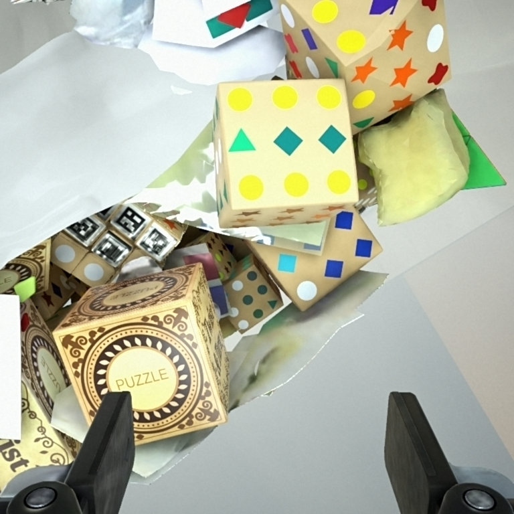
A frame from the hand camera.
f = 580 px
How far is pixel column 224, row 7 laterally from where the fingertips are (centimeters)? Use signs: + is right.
-1.6
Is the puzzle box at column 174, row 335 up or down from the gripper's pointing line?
down
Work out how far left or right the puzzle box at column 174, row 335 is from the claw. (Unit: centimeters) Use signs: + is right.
-3.4
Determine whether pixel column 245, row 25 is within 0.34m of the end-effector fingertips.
yes
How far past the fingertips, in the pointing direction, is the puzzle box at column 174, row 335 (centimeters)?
7.9
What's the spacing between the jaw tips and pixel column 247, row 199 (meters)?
0.108
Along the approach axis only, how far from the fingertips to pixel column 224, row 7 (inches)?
6.8
